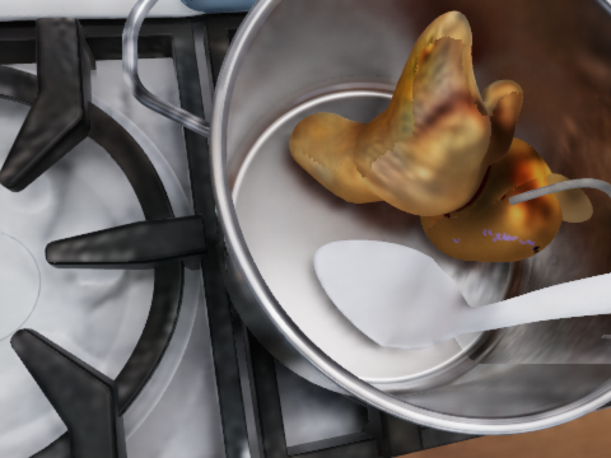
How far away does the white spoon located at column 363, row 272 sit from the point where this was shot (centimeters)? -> 15.4
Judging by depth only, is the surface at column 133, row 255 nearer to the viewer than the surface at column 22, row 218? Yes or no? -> yes
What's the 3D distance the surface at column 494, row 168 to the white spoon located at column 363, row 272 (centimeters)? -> 4.2
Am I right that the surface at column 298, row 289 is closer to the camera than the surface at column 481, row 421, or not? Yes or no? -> no
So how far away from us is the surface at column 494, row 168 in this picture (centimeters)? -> 14.0
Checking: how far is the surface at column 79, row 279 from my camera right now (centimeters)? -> 17.6
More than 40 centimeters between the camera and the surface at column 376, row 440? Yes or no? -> no
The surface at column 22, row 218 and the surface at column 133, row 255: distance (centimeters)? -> 4.6
